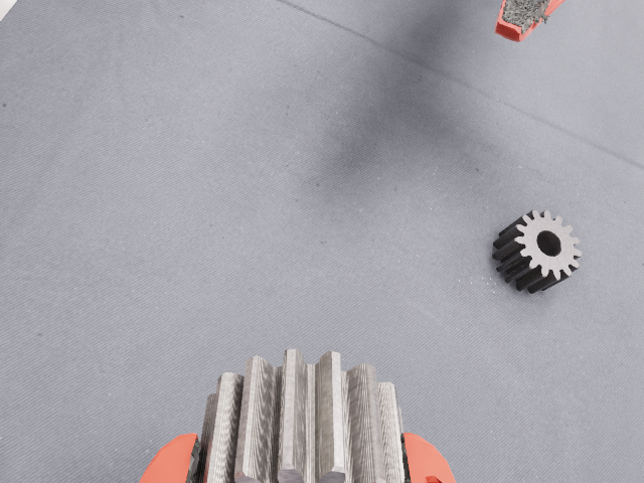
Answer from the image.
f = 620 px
From the lens, pixel (x=399, y=90) is about 38.9 cm away.
From the lens, pixel (x=182, y=10) is about 36.7 cm away.
From the lens, the metal gear @ (x=518, y=246) is about 34.0 cm away.
From the lens, pixel (x=612, y=397) is about 34.5 cm away.
From the lens, pixel (x=338, y=247) is about 33.5 cm away.
From the lens, pixel (x=386, y=78) is about 39.0 cm away.
